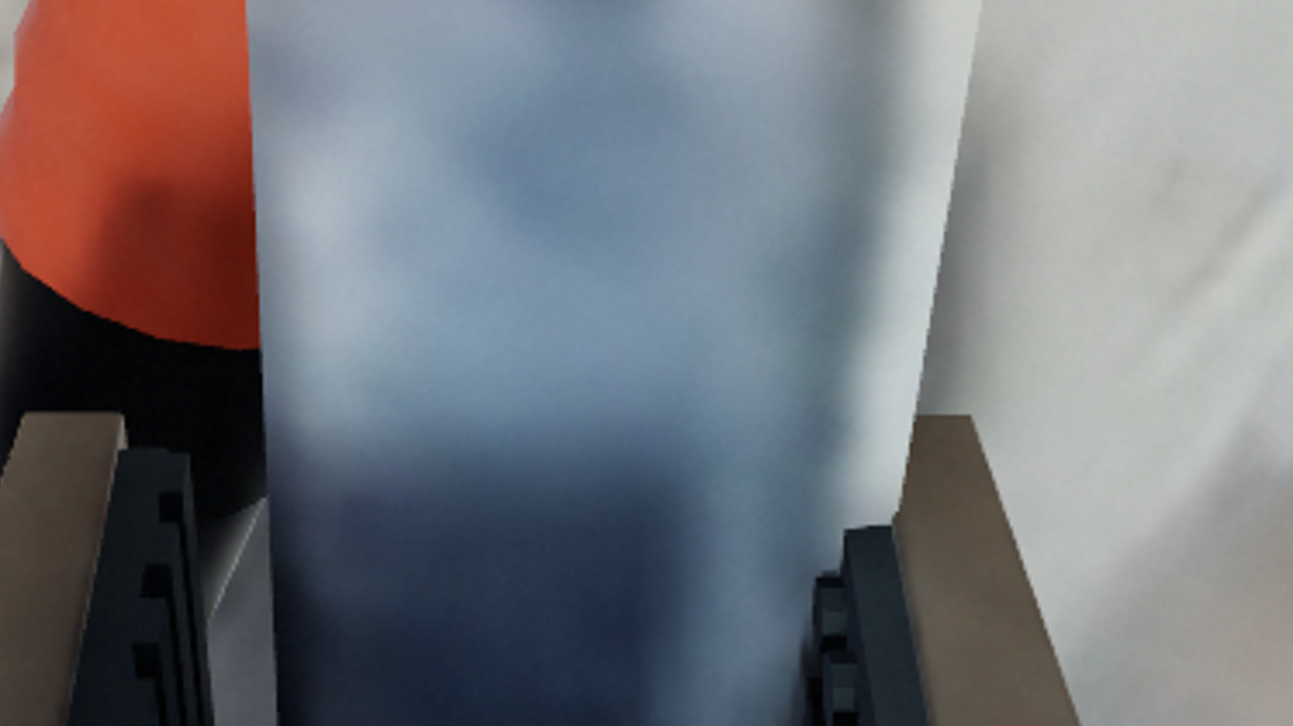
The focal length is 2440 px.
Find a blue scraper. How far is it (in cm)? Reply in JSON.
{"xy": [731, 36], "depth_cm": 8.9}
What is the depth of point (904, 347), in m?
0.096
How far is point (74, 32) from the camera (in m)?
0.140
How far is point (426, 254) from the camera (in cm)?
9.4
